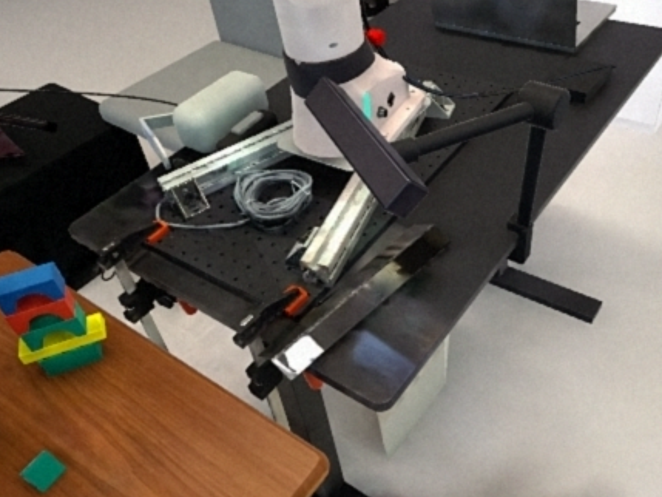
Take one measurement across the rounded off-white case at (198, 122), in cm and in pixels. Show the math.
Real span ≈ 22.2 cm
Endpoints: (151, 147), (265, 89)
Span in the image = √((265 - 151)² + (147 - 89)²) = 128 px
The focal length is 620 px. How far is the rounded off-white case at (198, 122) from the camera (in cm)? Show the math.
Distance = focal length × real span / span in the image = 620 × 22.2 / 128 = 107.5 cm
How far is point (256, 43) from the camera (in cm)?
189.6
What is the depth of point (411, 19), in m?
1.364
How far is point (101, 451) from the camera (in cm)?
63.0
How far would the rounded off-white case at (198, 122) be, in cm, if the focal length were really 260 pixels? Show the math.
Distance = focal length × real span / span in the image = 260 × 22.2 / 128 = 45.1 cm
